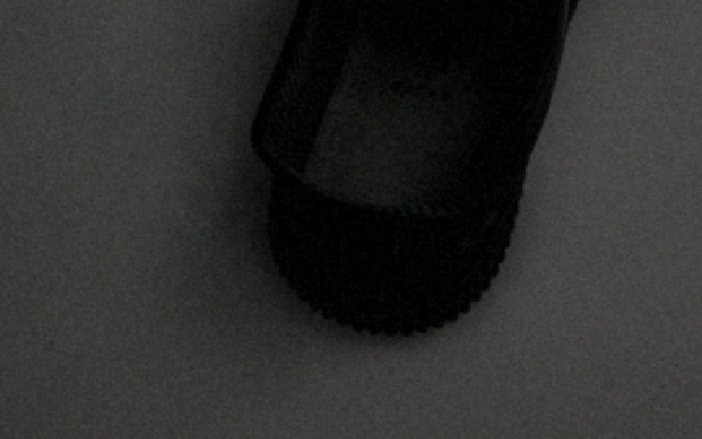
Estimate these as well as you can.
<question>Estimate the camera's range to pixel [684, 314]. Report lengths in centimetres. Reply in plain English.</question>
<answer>Its depth is about 31.2 cm.</answer>
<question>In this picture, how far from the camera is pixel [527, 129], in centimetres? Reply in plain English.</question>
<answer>25.9 cm from the camera.</answer>
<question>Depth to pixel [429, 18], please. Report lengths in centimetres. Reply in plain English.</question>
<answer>Estimated at 31.0 cm.</answer>
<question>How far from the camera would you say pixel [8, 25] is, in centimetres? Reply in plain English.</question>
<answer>It's about 34.4 cm away.</answer>
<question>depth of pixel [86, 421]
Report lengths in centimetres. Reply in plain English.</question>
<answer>I'd estimate 31.9 cm.</answer>
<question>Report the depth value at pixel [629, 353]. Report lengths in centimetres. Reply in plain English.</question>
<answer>The depth is 31.1 cm.</answer>
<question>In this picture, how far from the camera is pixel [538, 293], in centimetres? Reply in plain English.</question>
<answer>Close to 31.6 cm.</answer>
